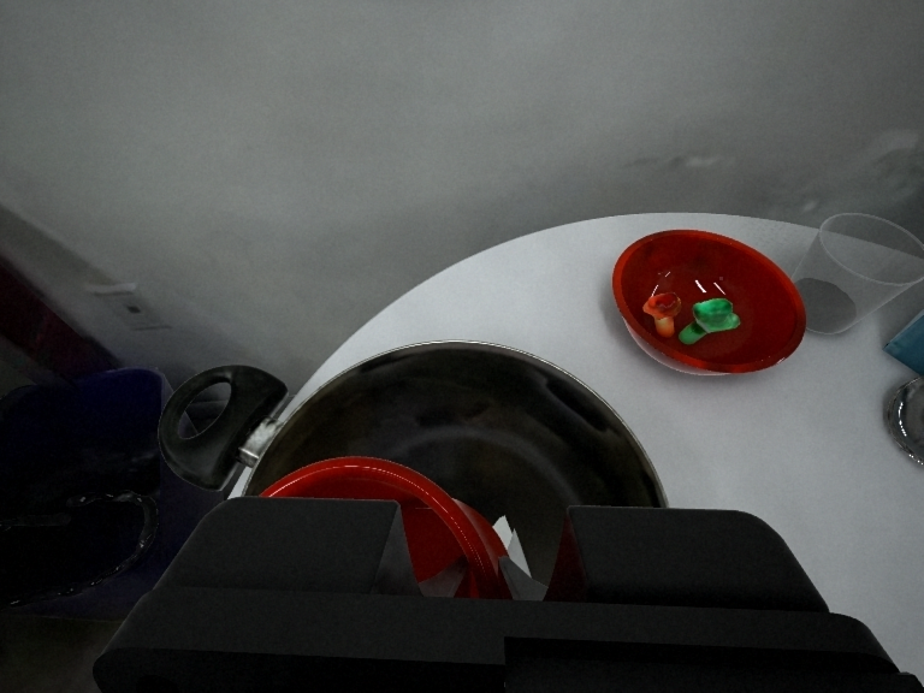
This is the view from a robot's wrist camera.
the clear cup seen at <834, 282> forward offset from the fingertips along the tool axis: 32 cm.
L/R of the clear cup seen at <834, 282> w.r.t. gripper: Right.
